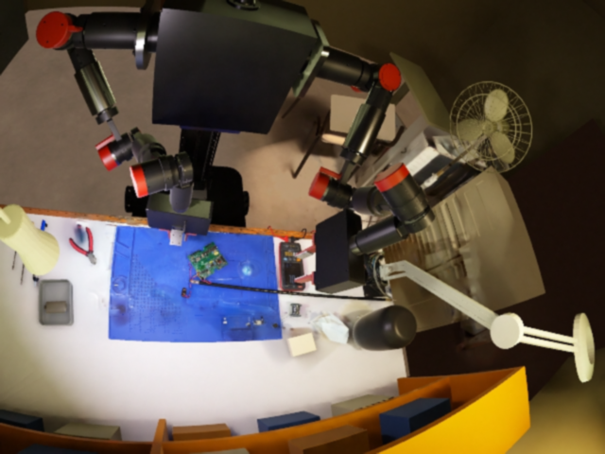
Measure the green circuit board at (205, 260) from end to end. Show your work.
True span ≈ 8.1 cm
Edges: (194, 268), (220, 252)
Span in pixels = √((220 − 194)² + (268 − 252)²) = 31 px
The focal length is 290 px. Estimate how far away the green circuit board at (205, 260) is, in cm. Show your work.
Distance = focal length × true span ÷ span in pixels = 290 × 8.1 ÷ 31 = 75.8 cm
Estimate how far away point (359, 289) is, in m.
0.897
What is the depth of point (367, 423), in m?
0.507
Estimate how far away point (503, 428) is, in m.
0.372
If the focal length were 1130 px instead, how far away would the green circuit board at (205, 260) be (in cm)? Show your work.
Distance = focal length × true span ÷ span in pixels = 1130 × 8.1 ÷ 31 = 295.3 cm
